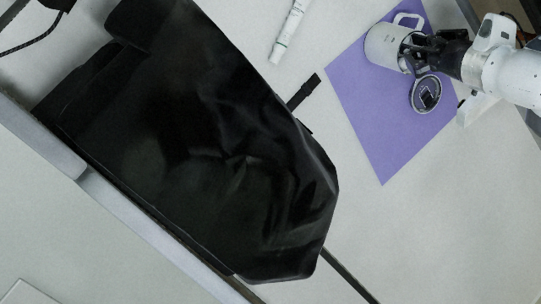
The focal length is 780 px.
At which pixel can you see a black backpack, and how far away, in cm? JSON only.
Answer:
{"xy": [268, 216], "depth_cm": 102.6}

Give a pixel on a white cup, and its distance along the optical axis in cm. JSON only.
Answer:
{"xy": [380, 46], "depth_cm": 147.4}

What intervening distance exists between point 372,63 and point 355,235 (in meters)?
0.378

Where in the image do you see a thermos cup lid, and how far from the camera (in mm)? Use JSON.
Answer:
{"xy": [428, 98], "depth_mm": 1659}

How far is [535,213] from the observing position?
2.029 metres

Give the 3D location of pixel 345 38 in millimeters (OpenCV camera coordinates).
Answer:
(143, -218, 1490)

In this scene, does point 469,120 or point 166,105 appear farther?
point 469,120

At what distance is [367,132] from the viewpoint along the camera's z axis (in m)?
1.596

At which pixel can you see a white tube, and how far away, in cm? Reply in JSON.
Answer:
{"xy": [287, 27], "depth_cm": 138.6}

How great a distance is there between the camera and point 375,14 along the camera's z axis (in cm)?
151.4

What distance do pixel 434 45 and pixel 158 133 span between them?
0.676m

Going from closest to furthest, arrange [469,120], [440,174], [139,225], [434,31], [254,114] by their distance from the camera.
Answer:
[139,225] → [254,114] → [469,120] → [434,31] → [440,174]

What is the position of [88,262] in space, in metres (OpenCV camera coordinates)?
(-0.311, 0.188, 1.329)

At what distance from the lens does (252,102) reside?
1.038m

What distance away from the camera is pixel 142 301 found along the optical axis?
1.418 m

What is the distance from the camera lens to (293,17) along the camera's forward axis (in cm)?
138.7

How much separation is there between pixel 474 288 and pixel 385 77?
70.5 centimetres

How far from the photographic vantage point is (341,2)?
1457 mm

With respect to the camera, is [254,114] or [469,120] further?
[469,120]

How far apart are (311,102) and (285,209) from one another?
1.598ft

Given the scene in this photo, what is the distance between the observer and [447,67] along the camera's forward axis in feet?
4.406
